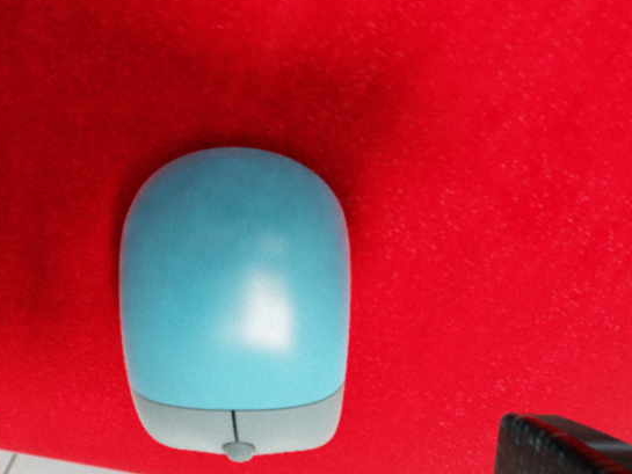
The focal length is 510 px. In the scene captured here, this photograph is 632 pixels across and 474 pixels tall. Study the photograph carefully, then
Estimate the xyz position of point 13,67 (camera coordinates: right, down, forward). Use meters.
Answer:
(-0.068, -0.038, 0.112)

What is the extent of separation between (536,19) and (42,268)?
0.138m

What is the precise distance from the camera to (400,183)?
13.2 centimetres

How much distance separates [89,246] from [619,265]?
0.486ft

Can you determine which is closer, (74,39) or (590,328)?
(74,39)

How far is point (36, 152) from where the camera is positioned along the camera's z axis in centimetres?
12.2

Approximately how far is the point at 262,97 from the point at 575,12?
0.069 m

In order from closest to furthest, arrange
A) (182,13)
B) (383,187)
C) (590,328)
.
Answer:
(182,13) → (383,187) → (590,328)

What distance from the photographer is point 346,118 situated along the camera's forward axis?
0.123 meters

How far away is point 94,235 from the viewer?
134 millimetres

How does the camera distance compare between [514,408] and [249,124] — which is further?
[514,408]

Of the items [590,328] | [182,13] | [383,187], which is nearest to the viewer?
[182,13]

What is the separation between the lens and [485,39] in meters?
0.117

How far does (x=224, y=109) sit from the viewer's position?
12.0cm

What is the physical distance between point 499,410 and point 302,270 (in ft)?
0.362

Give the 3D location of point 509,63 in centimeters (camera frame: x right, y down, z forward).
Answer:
(4.3, -3.9, 12.0)

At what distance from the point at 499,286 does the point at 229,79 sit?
9.5cm

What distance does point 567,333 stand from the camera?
0.527ft

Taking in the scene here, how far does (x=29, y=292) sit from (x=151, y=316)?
0.198 feet

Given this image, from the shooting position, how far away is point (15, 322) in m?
0.147

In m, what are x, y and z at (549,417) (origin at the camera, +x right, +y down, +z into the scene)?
(0.034, 0.027, 0.076)

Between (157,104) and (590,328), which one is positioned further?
(590,328)

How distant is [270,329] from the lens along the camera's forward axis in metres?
0.105
